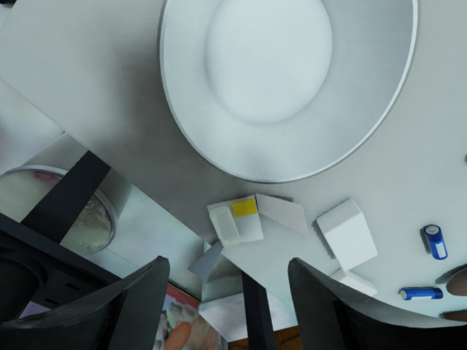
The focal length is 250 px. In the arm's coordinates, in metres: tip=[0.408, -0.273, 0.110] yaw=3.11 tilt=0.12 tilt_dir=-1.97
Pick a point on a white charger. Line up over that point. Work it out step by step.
White charger: at (347, 234)
Where the gripper would land: (223, 170)
Gap right in the picture ≈ 0.114 m
Gap up in the picture ≈ -0.054 m
Picture right, in the arm's axes = (cos(yaw), sin(yaw)) = (cos(3.11), sin(3.11)) = (-1.000, 0.032)
Picture up, in the arm's axes = (-sin(yaw), cos(yaw)) = (-0.032, -1.000)
Move = gap right × picture right + gap up × picture up = 0.114 × (-1.000, 0.032) + (-0.054) × (-0.032, -1.000) = (-0.112, 0.058) m
New position = tip + move = (0.408, -0.273) + (-0.112, 0.058) = (0.296, -0.215) m
Length of the move = √((-0.112)² + 0.058²) = 0.126 m
Lined up before the move (within 0.02 m)? 0.126 ≥ 0.02, so no
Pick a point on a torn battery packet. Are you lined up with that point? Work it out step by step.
Torn battery packet: at (240, 217)
Where the gripper would land: (223, 170)
Gap right in the picture ≈ 0.016 m
Gap up in the picture ≈ -0.049 m
Picture right, in the arm's axes = (cos(yaw), sin(yaw)) = (cos(3.11), sin(3.11)) = (-1.000, 0.032)
Picture up, in the arm's axes = (-sin(yaw), cos(yaw)) = (-0.032, -1.000)
Move = gap right × picture right + gap up × picture up = 0.016 × (-1.000, 0.032) + (-0.049) × (-0.032, -1.000) = (-0.014, 0.050) m
New position = tip + move = (0.408, -0.273) + (-0.014, 0.050) = (0.394, -0.223) m
Length of the move = √((-0.014)² + 0.050²) = 0.052 m
Lined up (within 0.02 m)? 0.052 ≥ 0.02, so no
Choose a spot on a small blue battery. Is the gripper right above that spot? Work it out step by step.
Small blue battery: at (437, 239)
Where the gripper would land: (223, 170)
Gap right in the picture ≈ 0.219 m
Gap up in the picture ≈ -0.075 m
Picture right, in the arm's axes = (cos(yaw), sin(yaw)) = (cos(3.11), sin(3.11)) = (-1.000, 0.032)
Picture up, in the arm's axes = (-sin(yaw), cos(yaw)) = (-0.032, -1.000)
Move = gap right × picture right + gap up × picture up = 0.219 × (-1.000, 0.032) + (-0.075) × (-0.032, -1.000) = (-0.217, 0.082) m
New position = tip + move = (0.408, -0.273) + (-0.217, 0.082) = (0.191, -0.191) m
Length of the move = √((-0.217)² + 0.082²) = 0.232 m
Lined up (within 0.02 m)? 0.232 ≥ 0.02, so no
